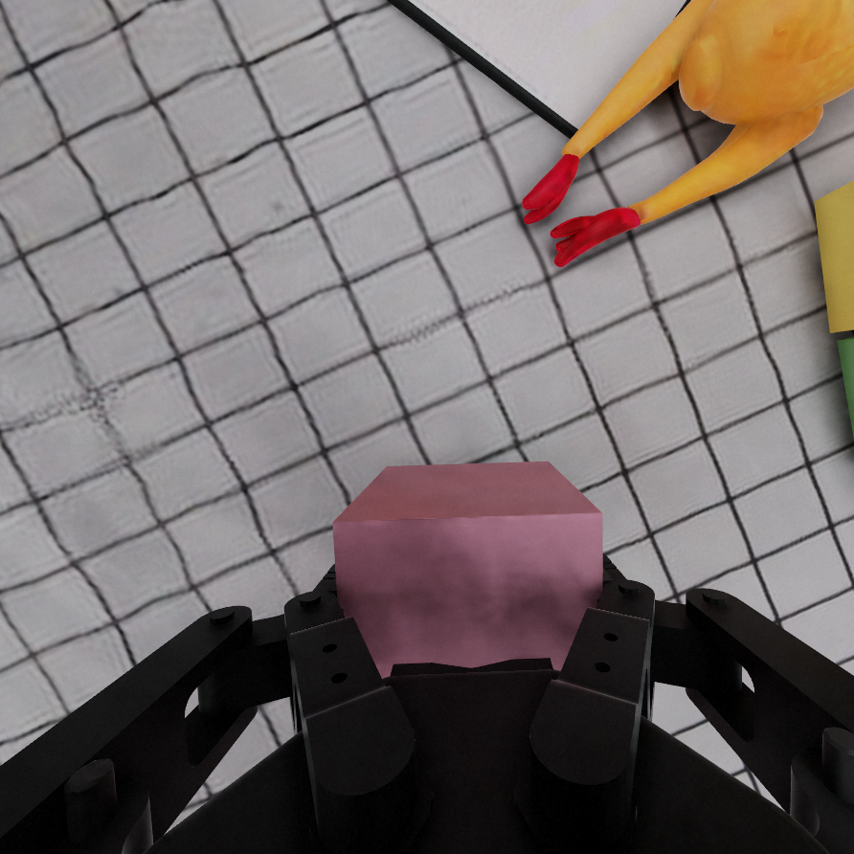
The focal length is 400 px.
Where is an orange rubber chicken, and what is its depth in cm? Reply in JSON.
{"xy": [739, 41], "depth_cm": 16.3}
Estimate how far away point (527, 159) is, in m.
0.208
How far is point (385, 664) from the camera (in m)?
0.108
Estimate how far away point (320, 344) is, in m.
0.214
